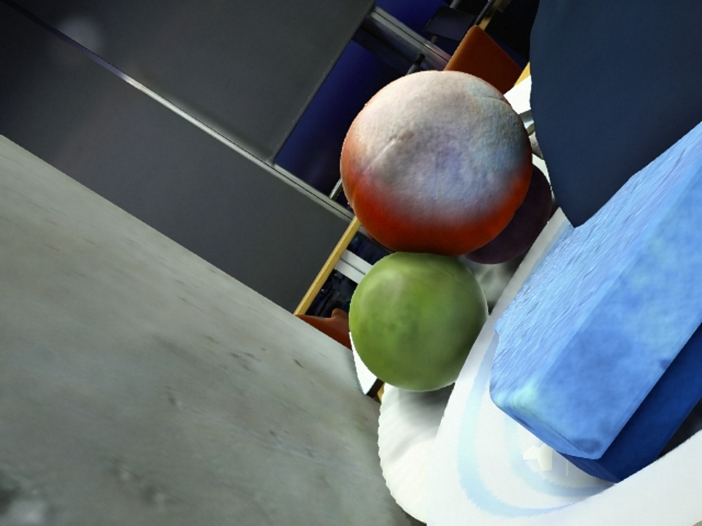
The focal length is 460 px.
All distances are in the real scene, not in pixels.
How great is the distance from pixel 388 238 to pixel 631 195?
106 mm

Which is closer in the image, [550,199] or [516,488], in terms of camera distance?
[516,488]

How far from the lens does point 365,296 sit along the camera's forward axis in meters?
0.20

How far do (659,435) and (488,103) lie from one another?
0.446 ft

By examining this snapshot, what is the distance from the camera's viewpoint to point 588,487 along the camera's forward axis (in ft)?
0.28

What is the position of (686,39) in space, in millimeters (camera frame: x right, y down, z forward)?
(71, -47, 98)

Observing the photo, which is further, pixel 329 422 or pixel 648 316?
pixel 329 422

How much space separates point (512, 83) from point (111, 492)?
7.083ft

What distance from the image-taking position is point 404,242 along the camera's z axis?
7.63 inches

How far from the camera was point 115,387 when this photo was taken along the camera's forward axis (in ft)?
0.42

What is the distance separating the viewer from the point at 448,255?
202 millimetres

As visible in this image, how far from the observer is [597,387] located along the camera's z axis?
0.225 feet

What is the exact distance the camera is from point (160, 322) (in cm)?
20.3

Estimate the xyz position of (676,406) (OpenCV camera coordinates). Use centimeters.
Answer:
(4.8, 2.1, 6.9)

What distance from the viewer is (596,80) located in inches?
4.77

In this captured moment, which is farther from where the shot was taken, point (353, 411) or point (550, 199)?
point (353, 411)

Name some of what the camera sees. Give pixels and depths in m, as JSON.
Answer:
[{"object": "green round fruit", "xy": [420, 299], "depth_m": 0.183}]

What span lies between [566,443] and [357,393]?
23.8 cm
